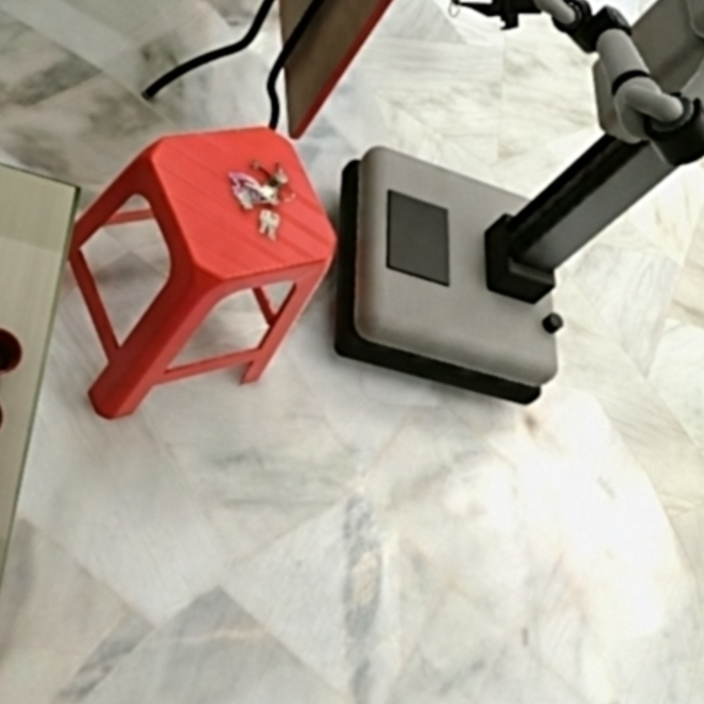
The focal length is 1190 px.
Measured across, the red plastic stool seen at 203,166 comes to 0.47 meters.
The distance from the camera to the red plastic stool seen at 203,166 is 1.98 meters.
